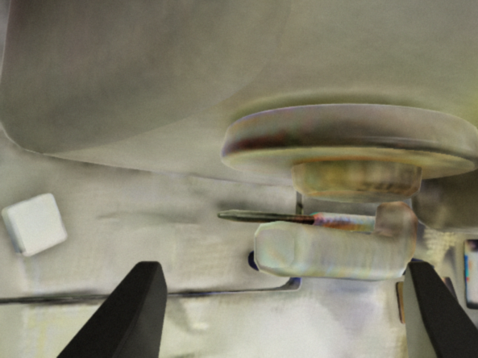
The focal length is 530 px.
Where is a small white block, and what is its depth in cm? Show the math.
Pixel: (33, 234)
Opposite edges: (25, 200), (44, 249)
Size in the image = sqrt((44 - 25)^2 + (249 - 200)^2) = 53 px
Real size: about 1.7 cm
Depth = focal length * real size / size in the image = 530 * 1.7 / 53 = 17.0 cm
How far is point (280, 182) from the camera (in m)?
0.246
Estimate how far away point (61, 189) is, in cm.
18.4
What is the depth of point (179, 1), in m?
0.107
